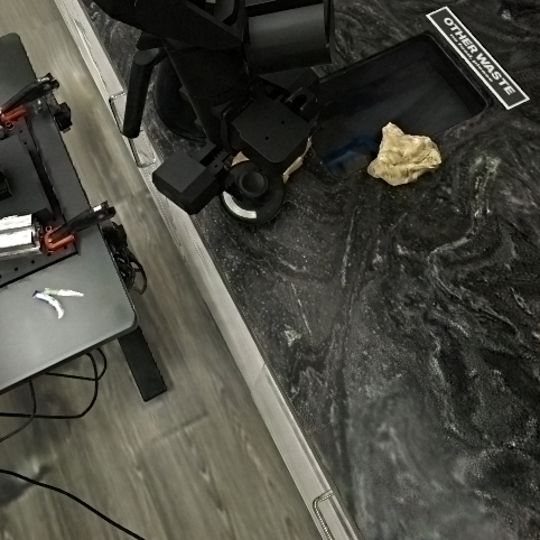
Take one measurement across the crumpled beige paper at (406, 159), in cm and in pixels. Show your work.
Physical size ~ 6.9 cm
Endpoints: (379, 149), (434, 170)
Size in the image = sqrt((434 - 379)**2 + (170 - 149)**2) = 59 px
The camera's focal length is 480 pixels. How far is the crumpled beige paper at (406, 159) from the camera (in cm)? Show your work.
Depth = focal length * physical size / size in the image = 480 * 6.9 / 59 = 56.1 cm
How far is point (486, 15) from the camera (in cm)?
66.9
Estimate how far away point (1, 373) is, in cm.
65.8
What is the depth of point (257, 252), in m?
0.568
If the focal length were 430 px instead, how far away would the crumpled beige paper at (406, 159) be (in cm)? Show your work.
Depth = focal length * physical size / size in the image = 430 * 6.9 / 59 = 50.3 cm
